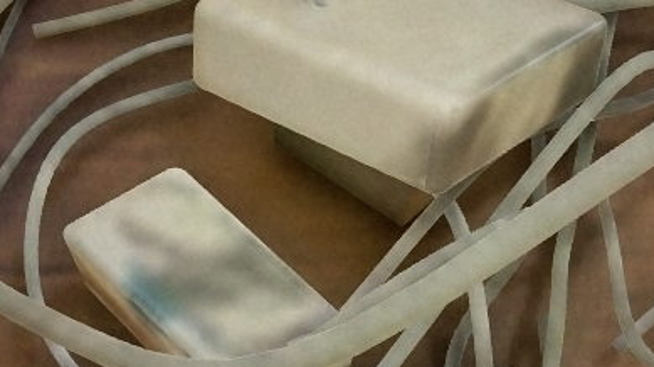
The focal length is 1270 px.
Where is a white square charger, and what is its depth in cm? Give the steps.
Pixel: (453, 41)
Endpoints: (195, 11), (536, 132)
Size in the image = √((536 − 195)² + (132 − 11)²) = 362 px
True size ≈ 8.0 cm
Distance = focal length × true size ÷ size in the image = 1270 × 8.0 ÷ 362 = 28.1 cm
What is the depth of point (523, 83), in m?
0.271
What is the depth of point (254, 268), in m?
0.268
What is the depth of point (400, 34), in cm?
27.5
